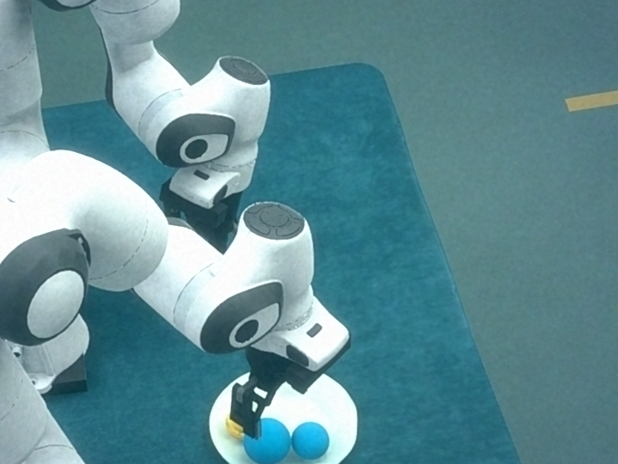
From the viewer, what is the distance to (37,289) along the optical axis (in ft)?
4.986

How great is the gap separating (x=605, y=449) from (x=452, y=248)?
573 millimetres

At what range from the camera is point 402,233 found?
2582 mm

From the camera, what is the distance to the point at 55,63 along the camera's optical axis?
13.059 ft

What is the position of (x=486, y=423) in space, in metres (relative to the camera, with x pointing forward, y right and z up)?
(2.330, 0.238, -0.255)

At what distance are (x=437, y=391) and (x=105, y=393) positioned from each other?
45.0 centimetres

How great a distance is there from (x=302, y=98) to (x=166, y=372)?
0.604 metres

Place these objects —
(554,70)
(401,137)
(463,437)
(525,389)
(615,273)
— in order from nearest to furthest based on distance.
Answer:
(463,437) < (401,137) < (525,389) < (615,273) < (554,70)

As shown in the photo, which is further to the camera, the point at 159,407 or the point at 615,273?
the point at 615,273

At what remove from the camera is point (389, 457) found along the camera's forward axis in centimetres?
228.9

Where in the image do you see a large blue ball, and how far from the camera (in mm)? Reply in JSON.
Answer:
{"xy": [269, 455], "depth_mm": 2240}

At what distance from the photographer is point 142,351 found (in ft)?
7.932

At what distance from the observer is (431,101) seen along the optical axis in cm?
389.0

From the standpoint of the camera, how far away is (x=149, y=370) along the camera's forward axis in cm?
239.2

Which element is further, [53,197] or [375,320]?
[375,320]

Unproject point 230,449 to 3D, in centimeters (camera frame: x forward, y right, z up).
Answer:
(228.0, -10.2, -28.5)

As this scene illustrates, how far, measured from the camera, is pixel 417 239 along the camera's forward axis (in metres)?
2.574

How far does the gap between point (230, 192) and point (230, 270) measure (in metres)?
0.463

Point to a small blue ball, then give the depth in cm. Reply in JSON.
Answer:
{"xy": [312, 442], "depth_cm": 224.8}
